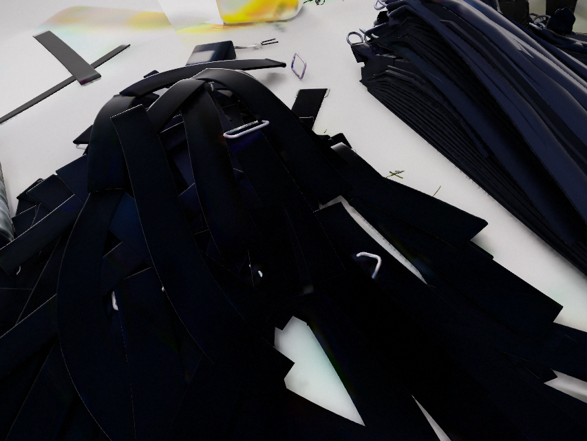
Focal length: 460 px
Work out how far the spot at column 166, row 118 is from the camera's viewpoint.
0.483 m

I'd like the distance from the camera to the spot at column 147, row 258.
0.397 m

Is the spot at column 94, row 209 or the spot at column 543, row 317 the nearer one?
the spot at column 543, row 317

